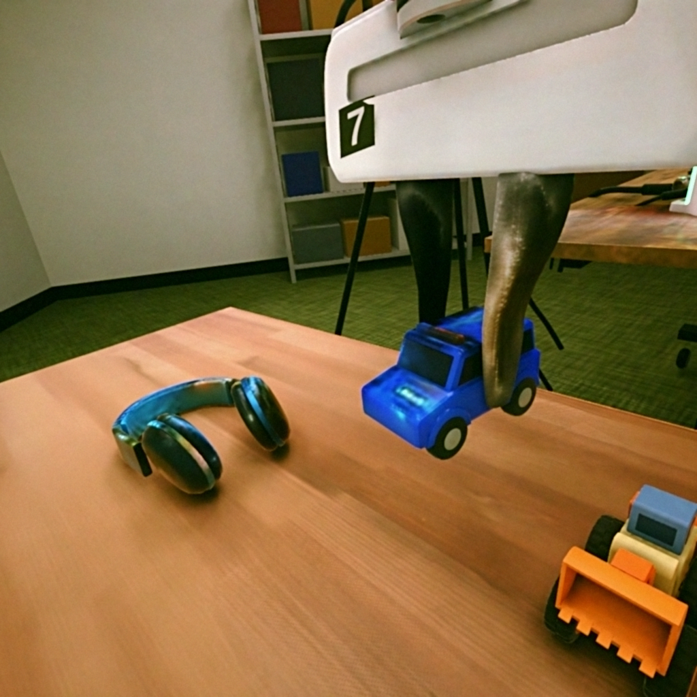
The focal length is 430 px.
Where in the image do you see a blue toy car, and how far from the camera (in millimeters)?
(429, 355), 216 millimeters

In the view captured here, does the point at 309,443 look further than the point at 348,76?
Yes

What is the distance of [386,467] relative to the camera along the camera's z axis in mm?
340

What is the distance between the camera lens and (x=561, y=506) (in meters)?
0.29

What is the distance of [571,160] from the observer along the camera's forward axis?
14.7 cm

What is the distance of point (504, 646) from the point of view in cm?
21.0

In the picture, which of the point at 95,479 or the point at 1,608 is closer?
the point at 1,608

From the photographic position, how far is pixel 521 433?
1.190 ft

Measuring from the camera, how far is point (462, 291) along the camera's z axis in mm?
1481

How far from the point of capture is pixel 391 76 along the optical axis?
0.20 metres

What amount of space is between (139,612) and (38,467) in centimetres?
21.8

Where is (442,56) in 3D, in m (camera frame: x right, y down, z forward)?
(0.039, -0.120, 0.179)

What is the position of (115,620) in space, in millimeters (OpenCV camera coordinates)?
(-131, 152, 244)

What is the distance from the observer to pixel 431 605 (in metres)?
0.23

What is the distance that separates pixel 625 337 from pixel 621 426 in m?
1.47

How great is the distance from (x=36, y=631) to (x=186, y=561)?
3.23 inches

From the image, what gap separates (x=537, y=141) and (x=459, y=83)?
4.4 cm

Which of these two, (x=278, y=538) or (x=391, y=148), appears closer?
(x=391, y=148)
